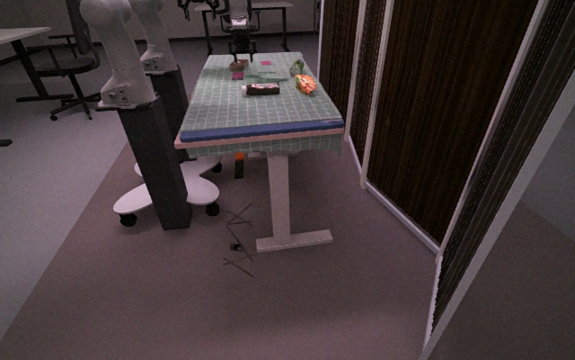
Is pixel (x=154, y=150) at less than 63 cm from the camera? no
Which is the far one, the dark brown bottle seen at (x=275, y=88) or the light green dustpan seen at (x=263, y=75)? light green dustpan
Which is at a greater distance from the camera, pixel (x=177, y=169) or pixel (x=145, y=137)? pixel (x=177, y=169)
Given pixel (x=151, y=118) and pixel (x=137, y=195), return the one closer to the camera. pixel (x=151, y=118)
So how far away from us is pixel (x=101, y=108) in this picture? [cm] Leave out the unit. 114
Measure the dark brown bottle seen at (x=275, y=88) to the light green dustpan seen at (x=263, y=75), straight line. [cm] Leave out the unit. 30
